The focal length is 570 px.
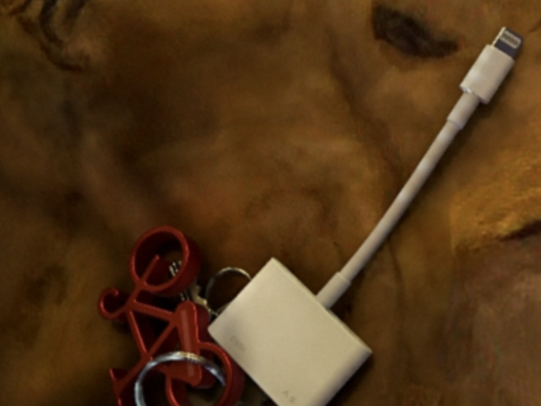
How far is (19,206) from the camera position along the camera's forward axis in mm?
180

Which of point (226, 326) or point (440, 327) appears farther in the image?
point (226, 326)

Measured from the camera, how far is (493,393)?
0.122 m

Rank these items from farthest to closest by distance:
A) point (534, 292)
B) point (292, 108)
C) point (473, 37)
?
point (292, 108), point (473, 37), point (534, 292)

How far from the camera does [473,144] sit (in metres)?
0.149

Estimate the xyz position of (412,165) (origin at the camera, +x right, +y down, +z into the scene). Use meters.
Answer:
(0.040, -0.011, 0.156)

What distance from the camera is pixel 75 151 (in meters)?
0.176

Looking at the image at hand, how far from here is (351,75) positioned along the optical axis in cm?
16.3

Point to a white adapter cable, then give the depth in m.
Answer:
[294, 367], 0.148 m

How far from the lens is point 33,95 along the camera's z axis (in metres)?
0.171

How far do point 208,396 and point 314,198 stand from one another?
0.063m

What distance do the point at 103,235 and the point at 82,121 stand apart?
0.036 metres

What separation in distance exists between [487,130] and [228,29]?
0.278 ft

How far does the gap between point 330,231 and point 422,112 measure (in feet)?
0.141

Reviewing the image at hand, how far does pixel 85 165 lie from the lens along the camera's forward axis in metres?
0.178

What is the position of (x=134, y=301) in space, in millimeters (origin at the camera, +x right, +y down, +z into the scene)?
(-37, 28, 166)

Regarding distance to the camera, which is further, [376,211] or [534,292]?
[376,211]

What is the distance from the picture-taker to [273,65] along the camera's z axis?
0.174 meters

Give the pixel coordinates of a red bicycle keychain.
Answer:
[226,390]
